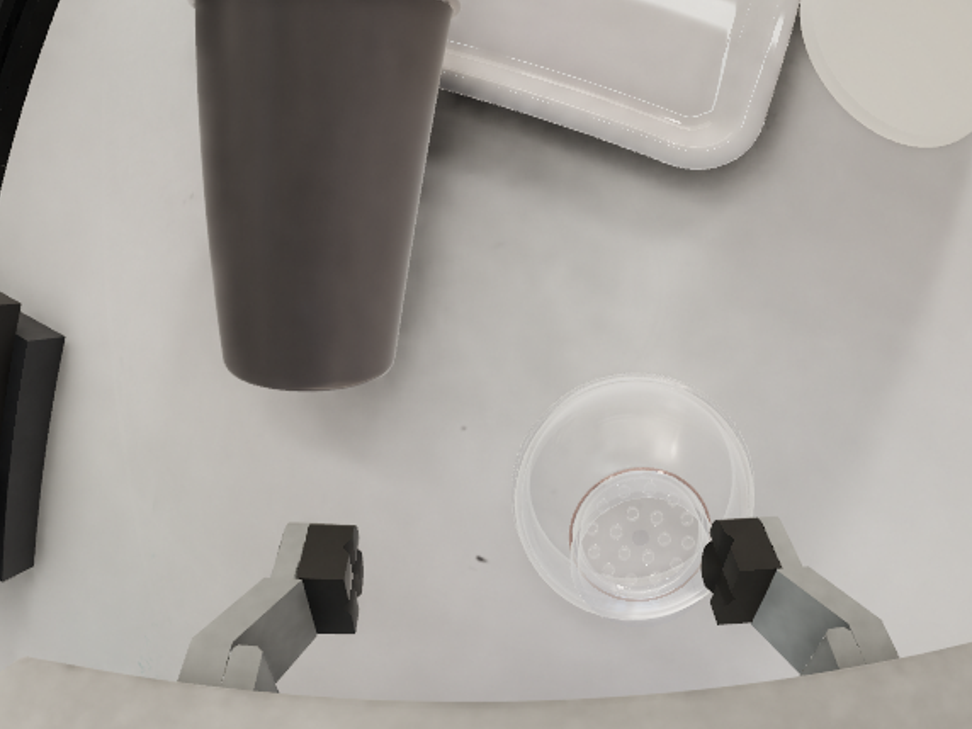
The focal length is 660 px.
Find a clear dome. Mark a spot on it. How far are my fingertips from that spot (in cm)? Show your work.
Where the fingertips would meet: pixel (538, 541), depth ≈ 13.8 cm
Clear dome: pixel (559, 491), depth ≈ 19.6 cm
Forward = object depth - fingertip depth = 19.6 - 13.8 = 5.8 cm
Right of the fingertips ≈ 1.3 cm
Down from the fingertips ≈ -0.2 cm
Straight-line distance = √(forward² + right² + down²) = √(5.8² + 1.3² + (-0.2)²) = 5.9 cm
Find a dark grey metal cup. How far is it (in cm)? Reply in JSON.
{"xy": [335, 79], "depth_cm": 15.9}
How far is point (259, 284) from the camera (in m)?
0.185
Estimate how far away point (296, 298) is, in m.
0.186
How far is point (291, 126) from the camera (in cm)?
16.3
